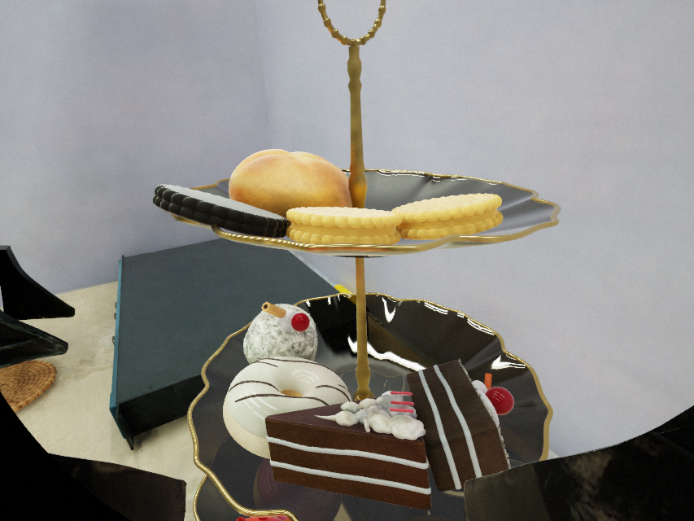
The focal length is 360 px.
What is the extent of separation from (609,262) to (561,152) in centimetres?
8.8

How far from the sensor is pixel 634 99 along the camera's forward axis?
229mm

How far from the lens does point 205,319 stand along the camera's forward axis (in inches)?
18.52

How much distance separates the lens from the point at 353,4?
0.448m

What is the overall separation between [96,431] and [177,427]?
0.278ft

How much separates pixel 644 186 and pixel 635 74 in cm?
6.9

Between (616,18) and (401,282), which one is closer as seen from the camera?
(616,18)

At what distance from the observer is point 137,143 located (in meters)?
0.689

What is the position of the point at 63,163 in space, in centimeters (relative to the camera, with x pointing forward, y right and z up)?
(64.1, -51.6, 17.7)

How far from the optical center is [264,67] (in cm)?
74.9

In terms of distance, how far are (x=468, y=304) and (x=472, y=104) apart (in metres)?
0.202

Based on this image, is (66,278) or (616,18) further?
(66,278)

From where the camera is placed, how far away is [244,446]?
176 mm

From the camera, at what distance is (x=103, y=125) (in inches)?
25.74

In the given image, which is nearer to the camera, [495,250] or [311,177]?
[311,177]

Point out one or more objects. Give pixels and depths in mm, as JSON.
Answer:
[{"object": "brown chocolate cake slice", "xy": [370, 442], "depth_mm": 153}, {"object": "black round cookie", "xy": [257, 218], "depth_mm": 125}]

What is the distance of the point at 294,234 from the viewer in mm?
138

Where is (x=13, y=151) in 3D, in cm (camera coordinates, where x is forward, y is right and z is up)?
(60.2, -57.2, 18.6)
